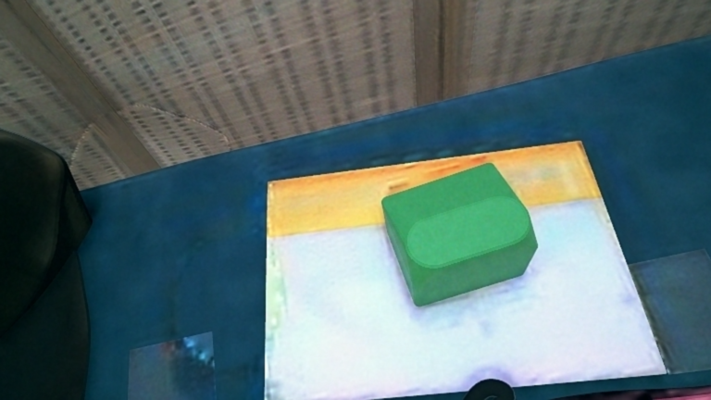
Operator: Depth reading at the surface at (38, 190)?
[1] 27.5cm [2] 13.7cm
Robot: [1]
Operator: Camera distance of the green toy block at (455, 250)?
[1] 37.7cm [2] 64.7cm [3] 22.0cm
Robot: [3]
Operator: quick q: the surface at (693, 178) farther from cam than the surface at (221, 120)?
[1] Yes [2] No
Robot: [2]
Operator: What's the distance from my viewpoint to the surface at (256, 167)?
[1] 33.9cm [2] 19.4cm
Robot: [1]
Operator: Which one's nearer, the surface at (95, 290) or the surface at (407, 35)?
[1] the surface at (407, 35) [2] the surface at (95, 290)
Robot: [2]
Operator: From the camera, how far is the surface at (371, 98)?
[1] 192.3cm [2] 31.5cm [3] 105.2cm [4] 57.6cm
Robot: [4]
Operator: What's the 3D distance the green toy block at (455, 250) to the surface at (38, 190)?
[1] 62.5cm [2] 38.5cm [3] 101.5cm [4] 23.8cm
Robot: [4]
